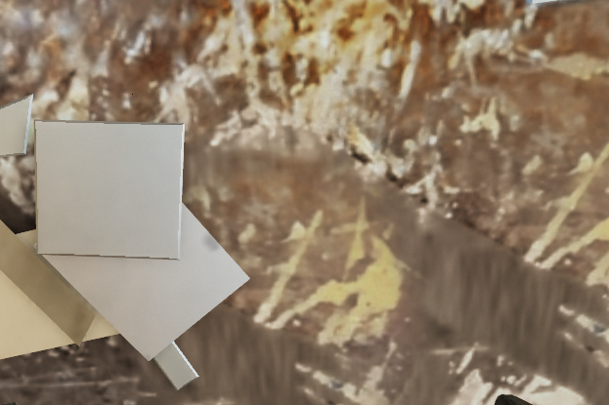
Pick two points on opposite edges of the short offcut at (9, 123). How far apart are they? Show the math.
True size ~ 3.0 cm
Endpoints: (5, 156), (12, 101)
Apparent size = sqrt((12 - 5)**2 + (156 - 101)**2) = 55 px
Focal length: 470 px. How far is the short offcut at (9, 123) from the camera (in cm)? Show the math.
Depth = focal length * true size / apparent size = 470 * 3.0 / 55 = 25.6 cm
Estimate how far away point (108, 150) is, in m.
0.251
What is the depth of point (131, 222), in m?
0.262
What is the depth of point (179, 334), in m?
0.283
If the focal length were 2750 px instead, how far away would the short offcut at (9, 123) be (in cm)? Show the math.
Depth = focal length * true size / apparent size = 2750 * 3.0 / 55 = 150.0 cm
